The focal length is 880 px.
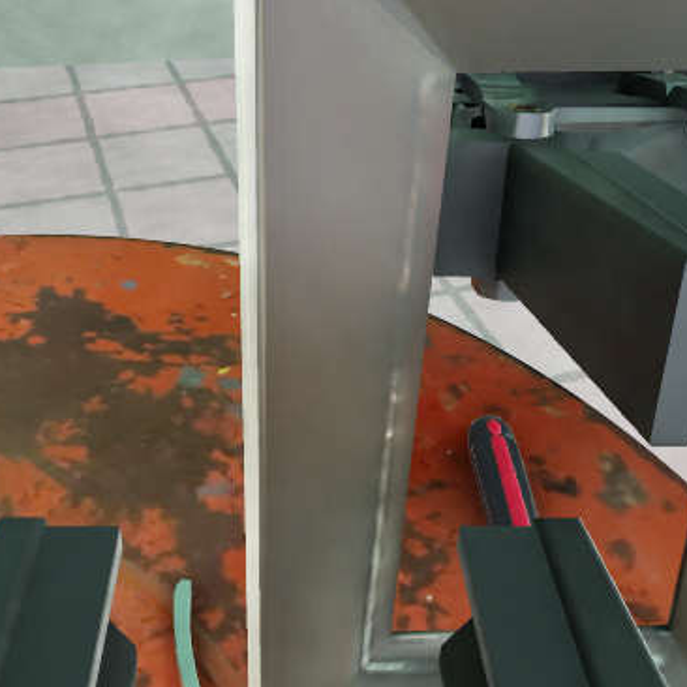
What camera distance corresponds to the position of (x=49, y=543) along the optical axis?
0.276ft

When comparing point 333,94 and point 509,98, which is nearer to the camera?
point 333,94

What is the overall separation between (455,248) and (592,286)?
0.039m

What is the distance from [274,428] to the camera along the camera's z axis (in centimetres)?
10.3

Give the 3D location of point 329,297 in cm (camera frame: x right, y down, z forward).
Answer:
(-0.2, -0.5, 9.7)

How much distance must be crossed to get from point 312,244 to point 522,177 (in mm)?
57

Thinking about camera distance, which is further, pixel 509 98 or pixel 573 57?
pixel 509 98

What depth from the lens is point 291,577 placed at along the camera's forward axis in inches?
4.41

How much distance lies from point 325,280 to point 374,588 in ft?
0.143

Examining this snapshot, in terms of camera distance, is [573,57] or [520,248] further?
[520,248]

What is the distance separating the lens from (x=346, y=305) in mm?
98

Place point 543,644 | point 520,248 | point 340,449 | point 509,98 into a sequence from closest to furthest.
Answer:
1. point 543,644
2. point 340,449
3. point 520,248
4. point 509,98

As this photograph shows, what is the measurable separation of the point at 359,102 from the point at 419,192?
1.2cm

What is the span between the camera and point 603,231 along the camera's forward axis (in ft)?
0.370

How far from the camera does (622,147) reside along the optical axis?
0.592 ft

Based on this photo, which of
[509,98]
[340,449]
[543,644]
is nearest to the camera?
[543,644]

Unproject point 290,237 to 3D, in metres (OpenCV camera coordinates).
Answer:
(-0.006, -0.011, 0.094)

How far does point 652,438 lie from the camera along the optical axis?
103 millimetres

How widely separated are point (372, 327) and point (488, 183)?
0.189 ft

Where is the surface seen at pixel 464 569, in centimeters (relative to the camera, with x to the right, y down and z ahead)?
(1.2, 2.2, 8.7)

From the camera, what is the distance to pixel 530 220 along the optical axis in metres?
0.137

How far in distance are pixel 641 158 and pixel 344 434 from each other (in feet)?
0.355

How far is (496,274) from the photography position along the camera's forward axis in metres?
0.154
